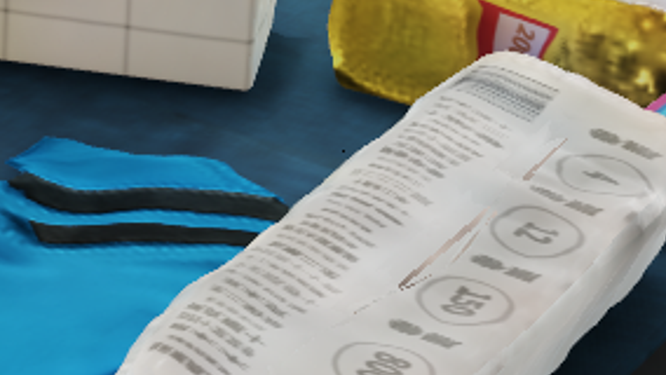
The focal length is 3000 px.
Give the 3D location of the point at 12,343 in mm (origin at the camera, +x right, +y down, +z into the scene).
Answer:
(-116, 56, 1092)

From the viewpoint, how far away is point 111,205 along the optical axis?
1185 mm

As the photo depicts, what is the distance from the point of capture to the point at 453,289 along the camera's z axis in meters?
1.016

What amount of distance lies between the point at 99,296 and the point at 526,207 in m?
0.170

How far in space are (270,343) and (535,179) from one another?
17.2 cm

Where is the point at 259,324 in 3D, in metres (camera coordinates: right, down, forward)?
(-0.024, 0.044, 0.968)

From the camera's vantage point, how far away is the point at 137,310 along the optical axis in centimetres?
111.6

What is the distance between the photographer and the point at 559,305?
3.359ft

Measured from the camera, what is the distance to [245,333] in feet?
3.151

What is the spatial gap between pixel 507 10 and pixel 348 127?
0.085m

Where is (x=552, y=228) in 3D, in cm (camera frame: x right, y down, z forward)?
(7.8, 1.5, 106.4)

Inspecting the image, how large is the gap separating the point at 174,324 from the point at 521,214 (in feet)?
0.539

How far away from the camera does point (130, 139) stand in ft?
4.146

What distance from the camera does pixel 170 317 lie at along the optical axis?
96.5 cm

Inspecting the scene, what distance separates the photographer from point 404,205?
3.450 ft

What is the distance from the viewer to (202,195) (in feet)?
3.890

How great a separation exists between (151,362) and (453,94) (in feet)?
0.763
